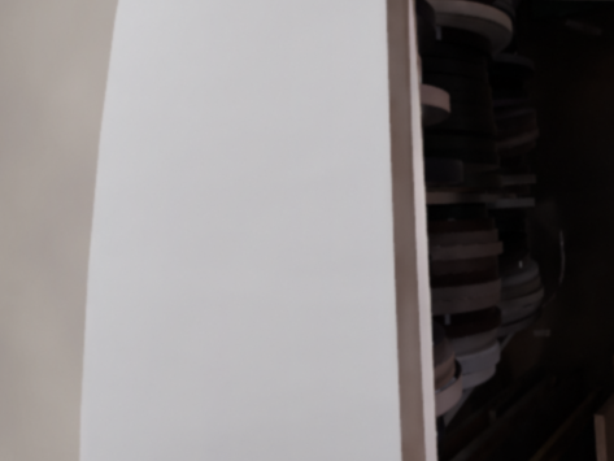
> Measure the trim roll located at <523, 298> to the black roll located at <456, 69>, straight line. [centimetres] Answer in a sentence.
distance from the trim roll located at <523, 298> to the black roll located at <456, 69> is roughly 71.6 cm
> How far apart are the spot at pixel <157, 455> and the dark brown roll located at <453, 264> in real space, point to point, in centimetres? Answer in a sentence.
Measured in 3D, the distance from the spot at pixel <157, 455> to the dark brown roll located at <453, 264> is 99.7 cm.
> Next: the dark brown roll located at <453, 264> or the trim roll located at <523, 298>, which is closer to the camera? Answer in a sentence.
Of the dark brown roll located at <453, 264> and the trim roll located at <523, 298>, nearest the camera position is the dark brown roll.
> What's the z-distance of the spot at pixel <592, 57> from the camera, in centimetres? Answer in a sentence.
The camera depth at the spot at pixel <592, 57> is 173.0 cm.
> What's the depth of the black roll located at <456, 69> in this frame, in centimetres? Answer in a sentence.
The black roll located at <456, 69> lies at roughly 101.6 cm from the camera.
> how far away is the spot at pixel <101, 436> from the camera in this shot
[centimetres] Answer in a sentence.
The spot at pixel <101, 436> sits 5.3 cm from the camera.
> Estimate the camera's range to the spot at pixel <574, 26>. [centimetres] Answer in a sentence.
The range from the camera to the spot at pixel <574, 26> is 173.5 cm.
